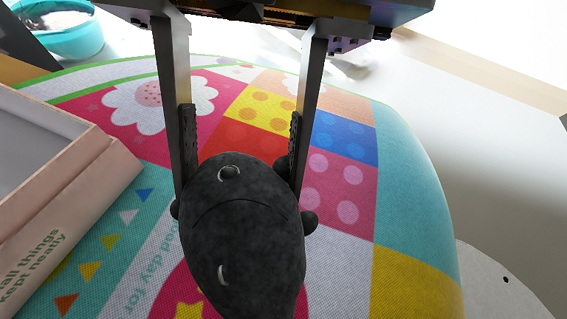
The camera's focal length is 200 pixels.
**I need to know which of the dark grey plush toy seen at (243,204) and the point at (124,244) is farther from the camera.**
point at (124,244)

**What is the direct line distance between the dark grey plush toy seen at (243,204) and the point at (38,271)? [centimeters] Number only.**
17.2

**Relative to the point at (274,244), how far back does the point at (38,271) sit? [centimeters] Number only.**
5.1

